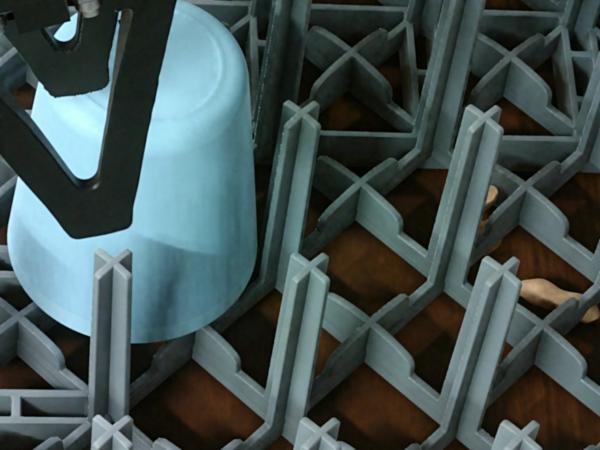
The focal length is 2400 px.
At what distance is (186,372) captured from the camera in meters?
0.741

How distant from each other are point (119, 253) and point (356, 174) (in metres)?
0.160

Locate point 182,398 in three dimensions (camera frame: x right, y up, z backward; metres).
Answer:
(-0.036, -0.053, -0.735)

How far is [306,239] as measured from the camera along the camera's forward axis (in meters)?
0.752

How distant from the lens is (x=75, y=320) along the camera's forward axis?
708 mm

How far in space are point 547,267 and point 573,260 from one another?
0.58 inches

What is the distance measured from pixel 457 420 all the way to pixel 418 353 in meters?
0.042

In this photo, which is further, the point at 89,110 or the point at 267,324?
the point at 267,324

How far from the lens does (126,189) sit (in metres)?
0.554

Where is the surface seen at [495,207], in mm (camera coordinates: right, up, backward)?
(64, 6, -790)

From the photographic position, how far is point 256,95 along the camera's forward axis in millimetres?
783

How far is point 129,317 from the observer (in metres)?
0.661

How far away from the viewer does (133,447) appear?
70.6 cm

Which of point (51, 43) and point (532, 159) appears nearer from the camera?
point (51, 43)

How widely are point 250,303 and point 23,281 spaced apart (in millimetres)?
72

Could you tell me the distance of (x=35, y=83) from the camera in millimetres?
784

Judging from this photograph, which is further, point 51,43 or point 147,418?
point 147,418
